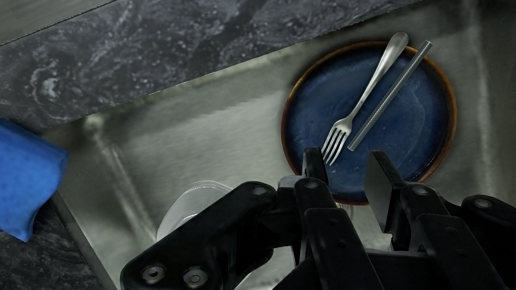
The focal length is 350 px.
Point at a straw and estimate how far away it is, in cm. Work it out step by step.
Position in the image: (374, 117)
Edges: (349, 149), (430, 41)
Span in the image = sqrt((430 - 349)^2 + (149 - 41)^2) = 135 px
True span ≈ 16.0 cm
Distance from the camera = focal length * true span / span in the image = 350 * 16.0 / 135 = 41.5 cm
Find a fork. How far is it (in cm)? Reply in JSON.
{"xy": [403, 38], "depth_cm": 40.9}
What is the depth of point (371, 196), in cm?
15.7
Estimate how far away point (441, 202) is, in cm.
11.4
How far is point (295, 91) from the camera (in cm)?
44.6
